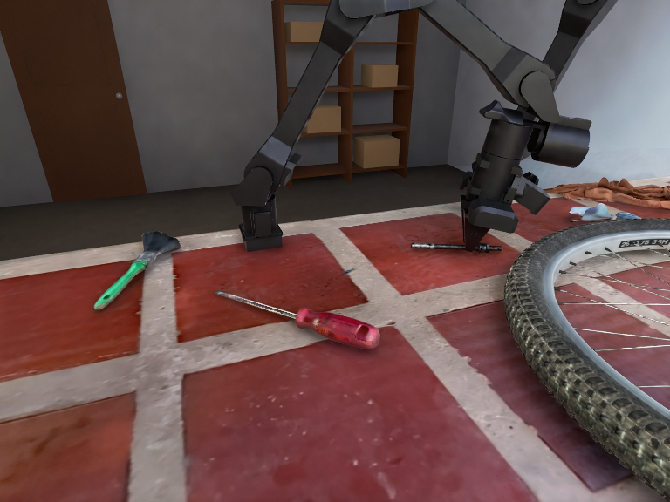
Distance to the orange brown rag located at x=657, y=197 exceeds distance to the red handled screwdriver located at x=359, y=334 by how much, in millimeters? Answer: about 440 millimetres
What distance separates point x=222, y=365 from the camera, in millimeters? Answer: about 449 millimetres
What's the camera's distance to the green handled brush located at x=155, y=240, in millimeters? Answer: about 662 millimetres
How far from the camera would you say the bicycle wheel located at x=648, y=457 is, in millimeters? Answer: about 294 millimetres
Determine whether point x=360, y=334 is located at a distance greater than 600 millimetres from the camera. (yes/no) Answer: no
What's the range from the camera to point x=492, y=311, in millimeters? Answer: about 536 millimetres
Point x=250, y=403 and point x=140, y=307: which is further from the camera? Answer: point x=140, y=307
